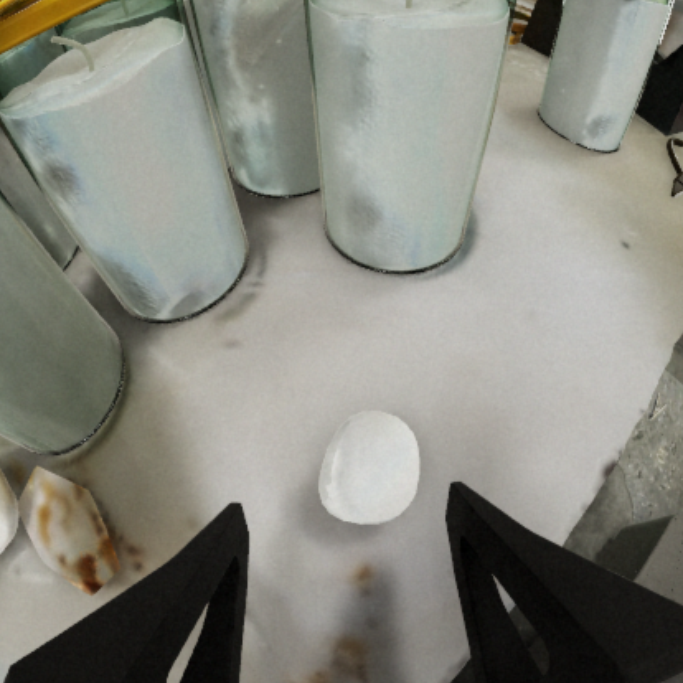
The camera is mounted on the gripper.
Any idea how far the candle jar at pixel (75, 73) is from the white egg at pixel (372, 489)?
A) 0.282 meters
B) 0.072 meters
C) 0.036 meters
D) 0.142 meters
D) 0.142 meters
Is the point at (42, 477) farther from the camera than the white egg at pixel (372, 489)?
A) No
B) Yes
B) Yes
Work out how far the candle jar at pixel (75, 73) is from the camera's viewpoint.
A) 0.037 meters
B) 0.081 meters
B) 0.081 meters
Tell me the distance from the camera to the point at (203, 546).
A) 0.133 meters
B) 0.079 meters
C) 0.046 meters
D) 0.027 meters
B) 0.079 meters
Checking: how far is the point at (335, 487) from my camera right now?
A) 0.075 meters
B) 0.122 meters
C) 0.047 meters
B) 0.122 meters
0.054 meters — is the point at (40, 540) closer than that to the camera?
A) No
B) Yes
A) No
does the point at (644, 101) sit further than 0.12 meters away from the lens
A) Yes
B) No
A) Yes
